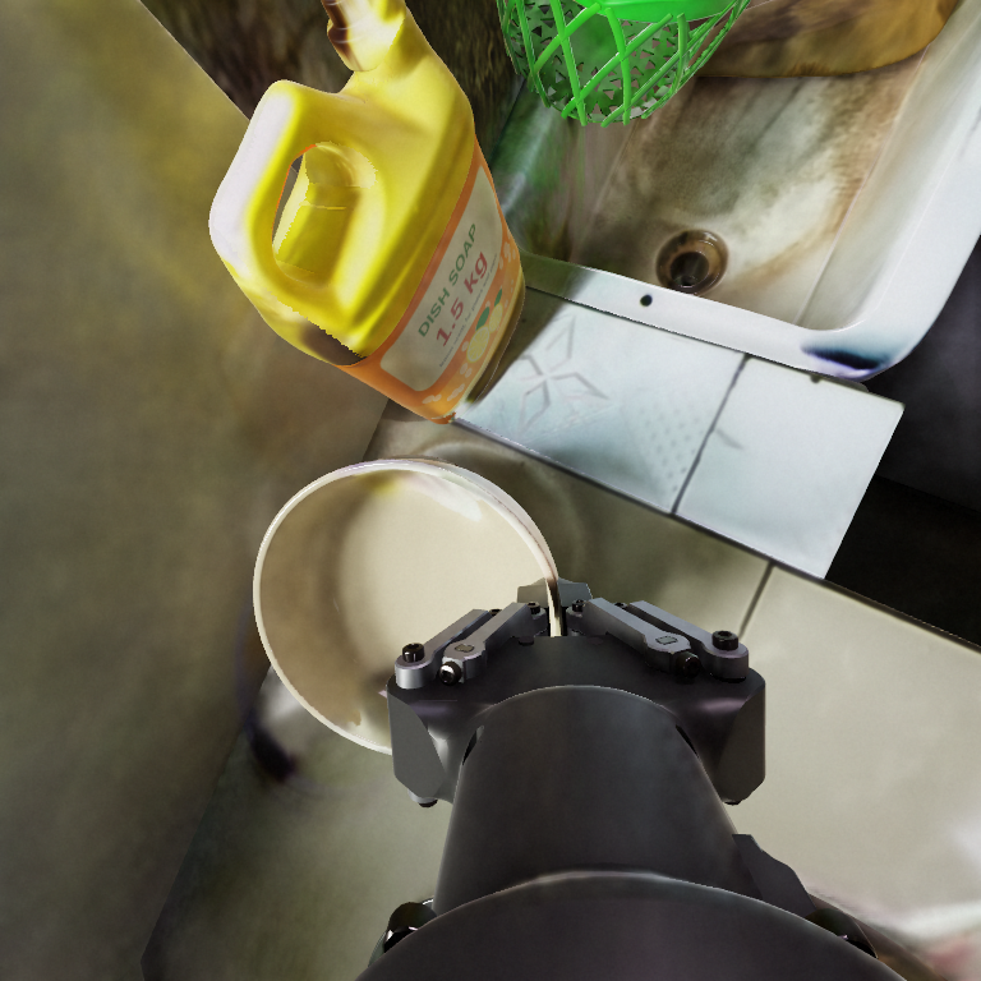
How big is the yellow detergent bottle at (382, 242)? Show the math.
Actual size: about 21.9 cm
Opposite edges: (285, 80), (476, 398)
Size in pixels = sqrt((476 - 285)^2 + (398 - 80)^2) = 371 px
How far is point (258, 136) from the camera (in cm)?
17.7
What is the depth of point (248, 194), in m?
0.177
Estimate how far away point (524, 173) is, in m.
0.402
